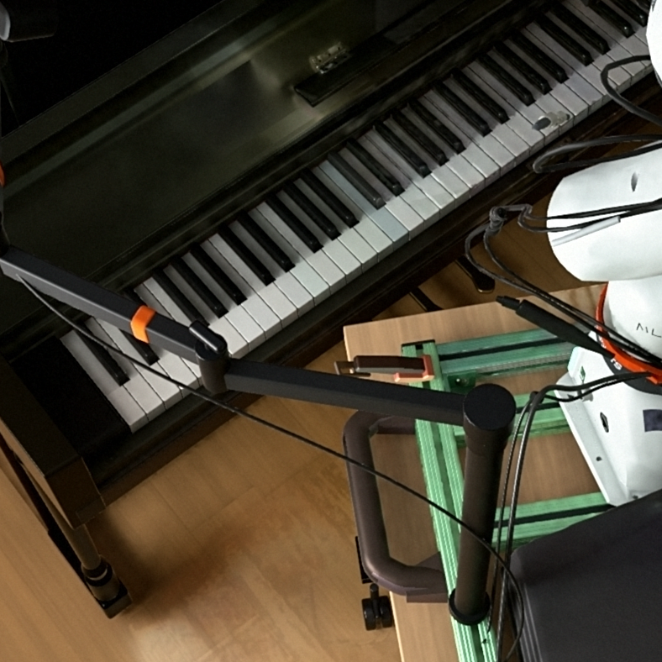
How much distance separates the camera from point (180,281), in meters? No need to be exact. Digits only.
1.8
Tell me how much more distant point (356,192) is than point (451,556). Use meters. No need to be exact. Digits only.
0.3
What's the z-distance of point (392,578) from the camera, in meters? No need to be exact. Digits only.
1.5
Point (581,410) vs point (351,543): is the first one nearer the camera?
yes
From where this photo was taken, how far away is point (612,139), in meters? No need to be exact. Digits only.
1.1
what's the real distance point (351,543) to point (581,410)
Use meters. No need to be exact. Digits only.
0.9
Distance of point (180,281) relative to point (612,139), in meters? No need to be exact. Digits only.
0.8
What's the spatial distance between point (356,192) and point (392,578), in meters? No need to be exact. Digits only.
0.5
